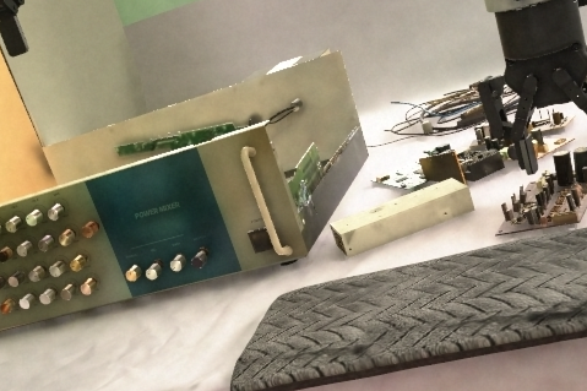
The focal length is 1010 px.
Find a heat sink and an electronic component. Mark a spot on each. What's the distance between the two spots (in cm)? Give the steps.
Heat sink: at (373, 232), depth ~ 104.8 cm
Electronic component: at (462, 163), depth ~ 115.3 cm
Difference in the image plane ~ 14.7 cm
Depth difference = 115.3 - 104.8 = 10.5 cm
Total distance = sqrt(difference in the image plane**2 + depth difference**2) = sqrt(14.7**2 + 10.5**2) = 18.1 cm
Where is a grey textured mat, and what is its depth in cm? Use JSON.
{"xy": [545, 287], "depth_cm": 77.0}
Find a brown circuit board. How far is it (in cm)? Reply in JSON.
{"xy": [544, 200], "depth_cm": 96.6}
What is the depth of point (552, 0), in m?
0.92
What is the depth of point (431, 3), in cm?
175.5
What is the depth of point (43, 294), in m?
1.16
